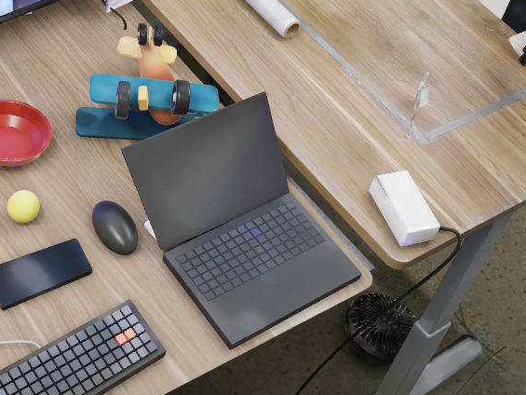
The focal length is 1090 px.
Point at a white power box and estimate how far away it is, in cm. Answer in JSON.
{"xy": [390, 190], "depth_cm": 202.3}
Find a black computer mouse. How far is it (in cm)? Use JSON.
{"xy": [112, 233], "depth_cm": 190.0}
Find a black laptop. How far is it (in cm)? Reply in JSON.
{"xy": [288, 255], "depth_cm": 195.7}
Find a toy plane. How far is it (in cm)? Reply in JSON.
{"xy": [163, 113], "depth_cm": 207.8}
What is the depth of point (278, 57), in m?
2.289
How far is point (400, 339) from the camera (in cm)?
283.7
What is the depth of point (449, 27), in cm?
247.0
